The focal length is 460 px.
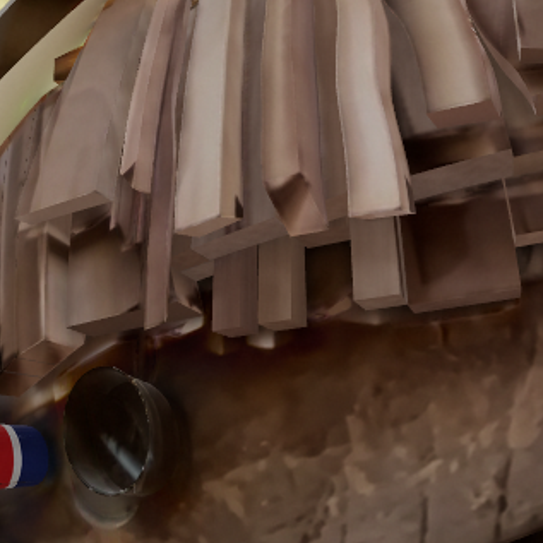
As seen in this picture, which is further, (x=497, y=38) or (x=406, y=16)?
(x=406, y=16)

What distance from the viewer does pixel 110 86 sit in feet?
1.304

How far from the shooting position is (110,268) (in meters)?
0.353

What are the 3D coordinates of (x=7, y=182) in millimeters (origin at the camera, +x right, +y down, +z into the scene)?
(-303, -110, 468)

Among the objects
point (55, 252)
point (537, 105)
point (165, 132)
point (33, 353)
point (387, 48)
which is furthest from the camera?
point (55, 252)

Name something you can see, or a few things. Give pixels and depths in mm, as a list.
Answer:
- wooden slat (444, 17): 239 mm

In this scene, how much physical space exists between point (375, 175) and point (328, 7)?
0.198 m

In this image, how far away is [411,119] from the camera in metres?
0.253

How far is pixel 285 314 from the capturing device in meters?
0.278

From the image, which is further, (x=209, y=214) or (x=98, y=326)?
(x=98, y=326)

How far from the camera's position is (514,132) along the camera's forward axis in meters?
0.227

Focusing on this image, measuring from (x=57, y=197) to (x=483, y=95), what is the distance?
1.065 ft

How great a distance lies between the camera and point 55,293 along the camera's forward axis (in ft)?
1.209

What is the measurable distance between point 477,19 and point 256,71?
0.542ft

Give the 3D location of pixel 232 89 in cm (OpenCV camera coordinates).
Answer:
(-2.7, -11.6, 28.1)

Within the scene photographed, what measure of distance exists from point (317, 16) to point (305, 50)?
76 millimetres

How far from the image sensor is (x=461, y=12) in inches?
9.14

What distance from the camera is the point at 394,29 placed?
287 millimetres
